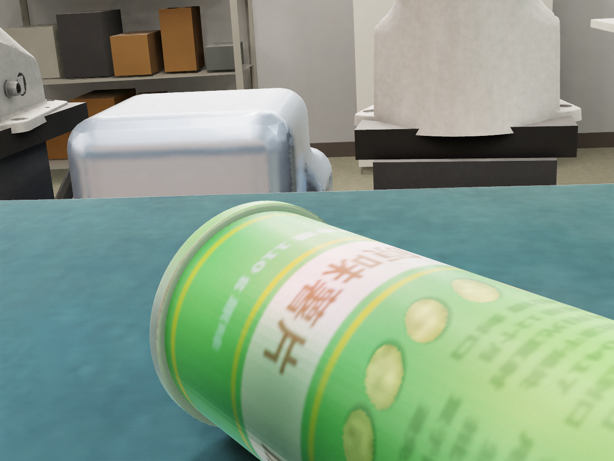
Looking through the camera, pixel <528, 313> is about 16.1 centimeters away.
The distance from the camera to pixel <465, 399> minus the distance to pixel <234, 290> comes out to -6.2 centimeters.
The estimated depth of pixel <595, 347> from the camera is 14.5 centimeters.
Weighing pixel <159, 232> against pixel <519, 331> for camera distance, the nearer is pixel <519, 331>.
